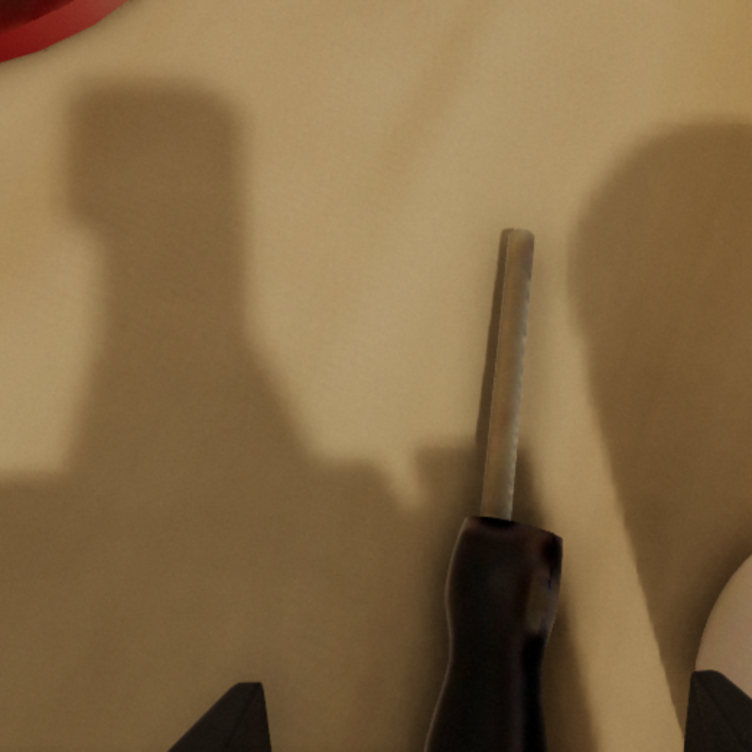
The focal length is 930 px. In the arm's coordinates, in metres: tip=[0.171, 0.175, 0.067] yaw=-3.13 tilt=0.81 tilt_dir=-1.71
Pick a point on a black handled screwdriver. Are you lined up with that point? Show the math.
Black handled screwdriver: pixel (508, 598)
Where the gripper would land if it went straight down: (435, 722)
Error right in the picture ≈ 0.011 m
Error up in the picture ≈ 0.018 m
Picture right, in the arm's axes = (cos(yaw), sin(yaw)) = (cos(-3.13), sin(-3.13)) = (-1.000, -0.012)
Picture up, in the arm's axes = (-sin(yaw), cos(yaw)) = (0.012, -1.000)
Move = error right × picture right + error up × picture up = 0.011 × (-1.000, -0.012) + 0.018 × (0.012, -1.000) = (-0.011, -0.018) m
New position = tip + move = (0.171, 0.175) + (-0.011, -0.018) = (0.160, 0.157) m
Distance to move = √((-0.011)² + (-0.018)²) = 0.021 m
Lined up (within 0.02 m)? 0.021 ≥ 0.02, so no
